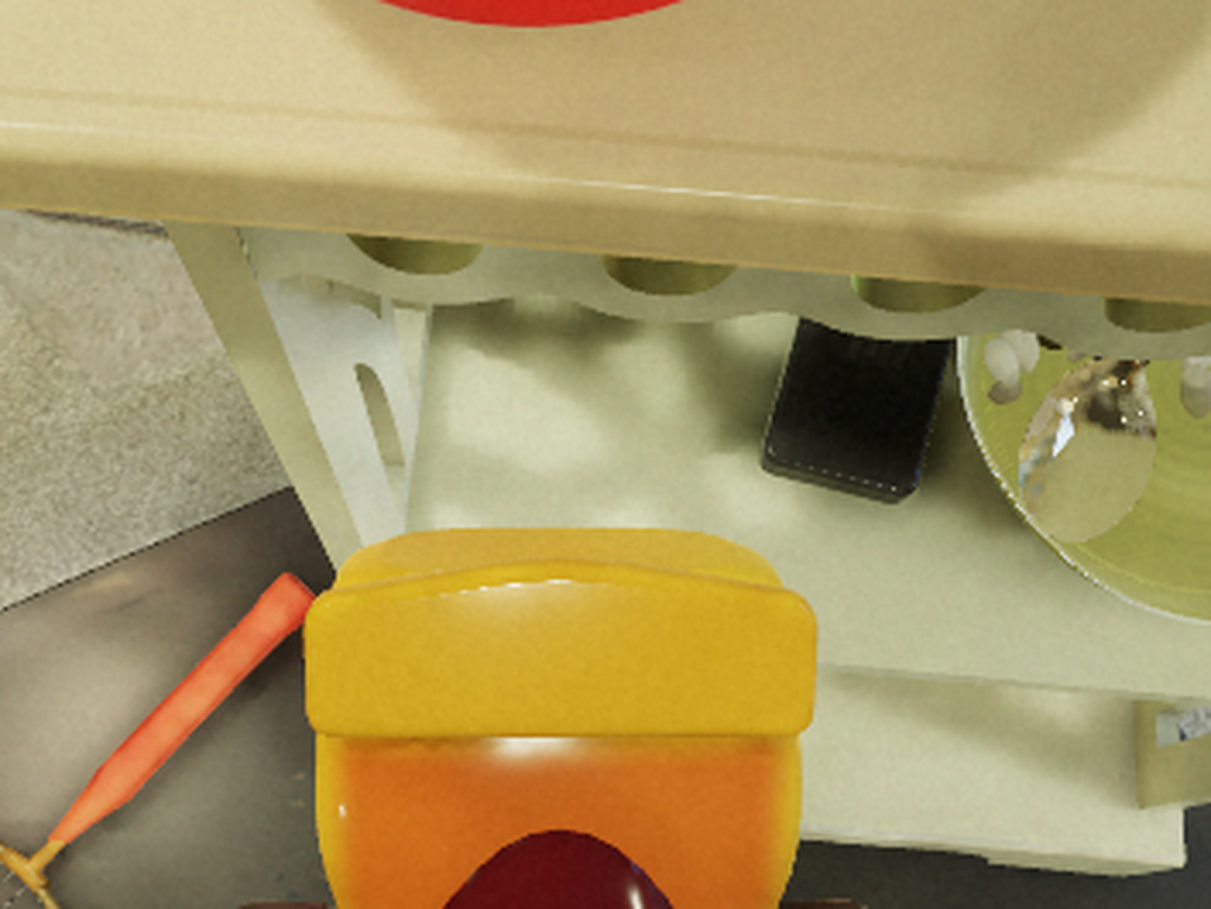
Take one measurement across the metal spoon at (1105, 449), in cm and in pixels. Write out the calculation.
Physical span ≈ 4.8 cm
Endpoints: (1019, 449), (1156, 449)
Span in the image = 1156 - 1019 = 137 px
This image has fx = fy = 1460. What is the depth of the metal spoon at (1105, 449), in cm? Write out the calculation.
Depth = focal length × physical span / span in the image = 1460 × 4.8 / 137 = 51.2 cm
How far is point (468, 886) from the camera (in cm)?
8.3
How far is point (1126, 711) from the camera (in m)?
0.794
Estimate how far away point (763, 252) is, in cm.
17.1
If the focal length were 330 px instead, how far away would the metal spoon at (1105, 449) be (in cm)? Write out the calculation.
Depth = focal length × physical span / span in the image = 330 × 4.8 / 137 = 11.6 cm
